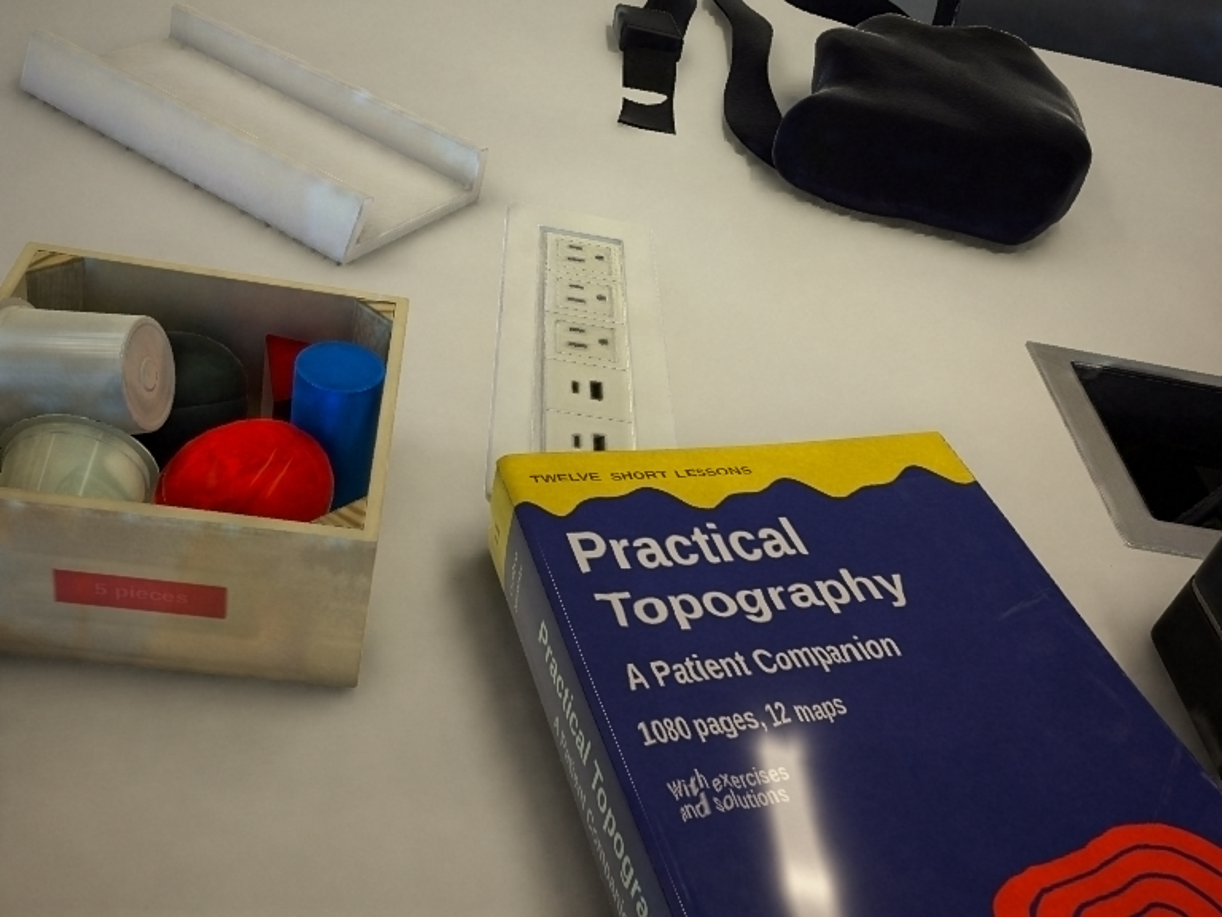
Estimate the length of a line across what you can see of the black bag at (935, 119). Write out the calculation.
Actual size ≈ 25.0 cm
Endpoints: (729, 73), (1091, 155)
Size in pixels = √((1091 − 729)² + (155 − 73)²) = 371 px
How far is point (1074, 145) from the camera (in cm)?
75.1
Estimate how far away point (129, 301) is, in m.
0.45
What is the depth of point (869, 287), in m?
0.69
